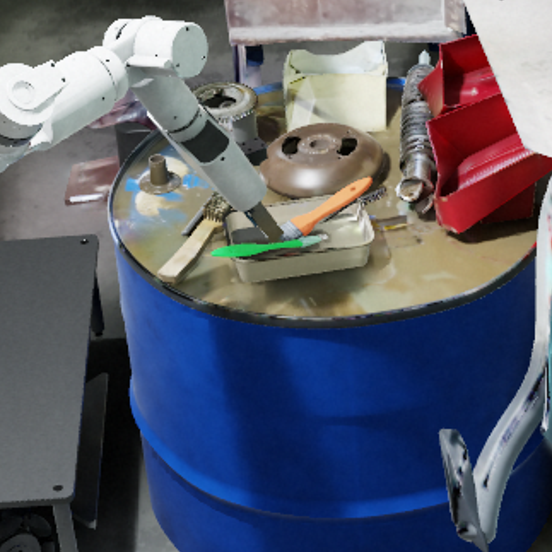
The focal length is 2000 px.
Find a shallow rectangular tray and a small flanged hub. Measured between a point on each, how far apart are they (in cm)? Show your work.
Shallow rectangular tray: at (356, 241), depth ≈ 241.4 cm
Small flanged hub: at (166, 178), depth ≈ 258.1 cm
Gap across the image ≈ 24.8 cm
Depth gap = 258.1 − 241.4 = 16.7 cm
Straight-line distance = √(gap across the image² + depth gap²) = √(24.8² + 16.7²) = 29.9 cm
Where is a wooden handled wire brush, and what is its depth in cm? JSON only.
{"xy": [200, 234], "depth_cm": 246.2}
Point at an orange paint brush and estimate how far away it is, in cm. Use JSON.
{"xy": [299, 228], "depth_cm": 242.9}
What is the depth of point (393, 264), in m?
2.394
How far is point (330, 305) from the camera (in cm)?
233.5
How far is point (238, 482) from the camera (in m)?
2.488
